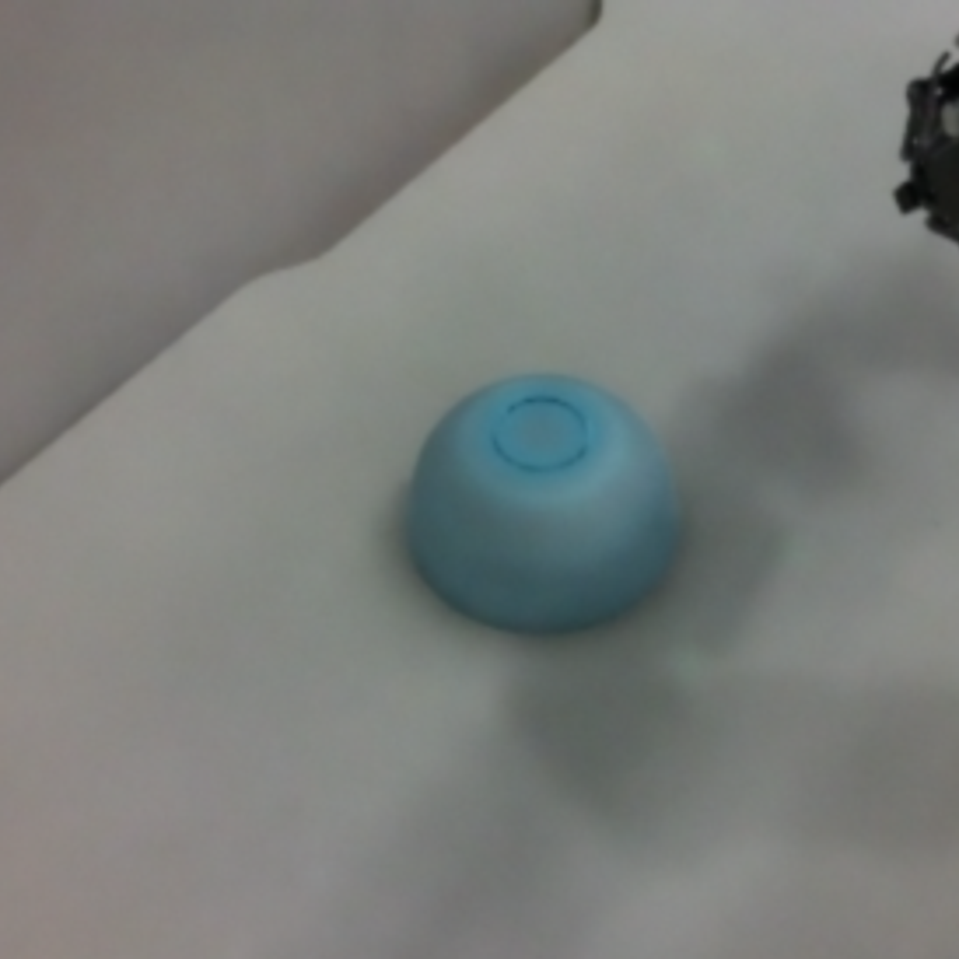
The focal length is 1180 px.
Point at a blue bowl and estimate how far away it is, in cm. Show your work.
Position in the image: (498, 519)
Edges: (406, 505), (679, 505)
Span in pixels = 679 - 406 = 273 px
Actual span ≈ 14.1 cm
Distance = focal length * actual span / span in pixels = 1180 * 14.1 / 273 = 60.9 cm
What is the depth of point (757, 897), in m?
0.527
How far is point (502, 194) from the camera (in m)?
0.808
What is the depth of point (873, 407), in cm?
67.7
